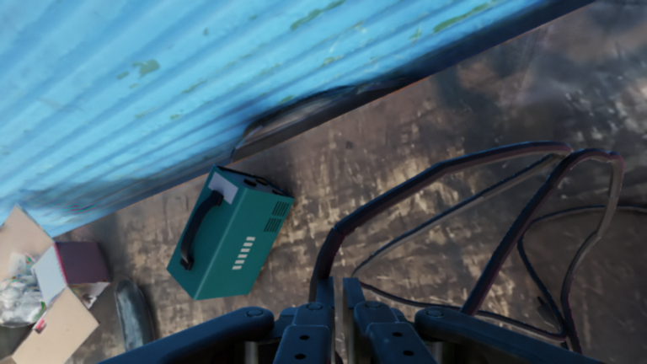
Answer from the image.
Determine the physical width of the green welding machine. around 172 millimeters
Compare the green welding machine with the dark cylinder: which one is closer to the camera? the green welding machine
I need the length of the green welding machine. around 265 millimeters
